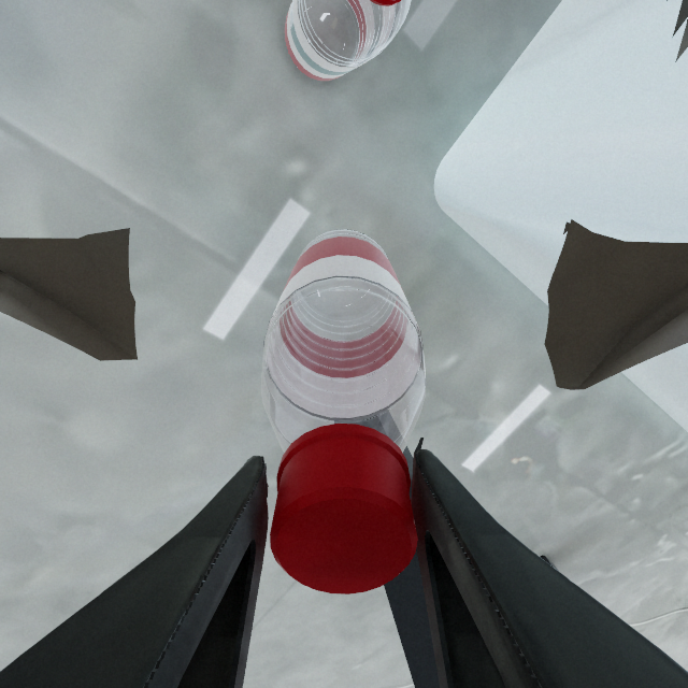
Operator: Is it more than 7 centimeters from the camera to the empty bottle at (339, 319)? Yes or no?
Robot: yes
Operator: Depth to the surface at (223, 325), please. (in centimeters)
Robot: 46.8 centimeters
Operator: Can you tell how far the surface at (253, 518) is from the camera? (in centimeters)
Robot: 8.6 centimeters
